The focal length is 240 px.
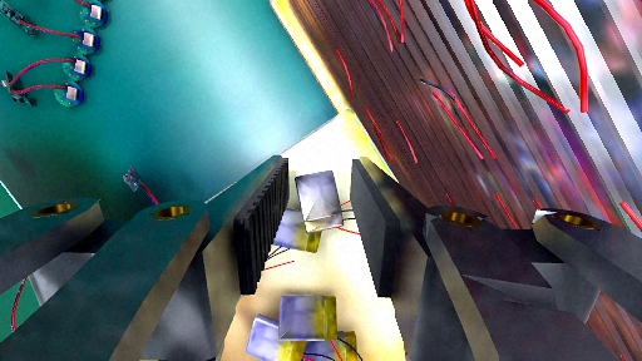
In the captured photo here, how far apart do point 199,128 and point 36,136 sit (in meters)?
0.105

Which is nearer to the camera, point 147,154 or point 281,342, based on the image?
point 281,342

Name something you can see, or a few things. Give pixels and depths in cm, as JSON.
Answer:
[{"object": "silver battery", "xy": [316, 196], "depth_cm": 11.8}]

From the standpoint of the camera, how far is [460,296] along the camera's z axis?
0.026 metres

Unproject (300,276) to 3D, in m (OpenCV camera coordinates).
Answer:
(-0.011, 0.052, 0.129)

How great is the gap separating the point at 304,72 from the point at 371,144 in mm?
77

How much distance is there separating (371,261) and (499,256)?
37mm

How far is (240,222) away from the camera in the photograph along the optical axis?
50mm

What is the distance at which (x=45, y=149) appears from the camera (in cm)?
15.8

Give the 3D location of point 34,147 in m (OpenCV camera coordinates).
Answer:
(-0.189, -0.022, 0.157)

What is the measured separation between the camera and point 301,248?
0.122 m

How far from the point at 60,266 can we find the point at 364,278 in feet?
0.395

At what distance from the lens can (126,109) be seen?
0.159 meters

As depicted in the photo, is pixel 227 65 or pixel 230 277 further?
pixel 227 65

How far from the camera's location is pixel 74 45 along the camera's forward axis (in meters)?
0.153

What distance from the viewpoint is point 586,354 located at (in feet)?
0.059

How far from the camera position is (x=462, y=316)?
0.025 m

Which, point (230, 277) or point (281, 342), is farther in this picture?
point (281, 342)
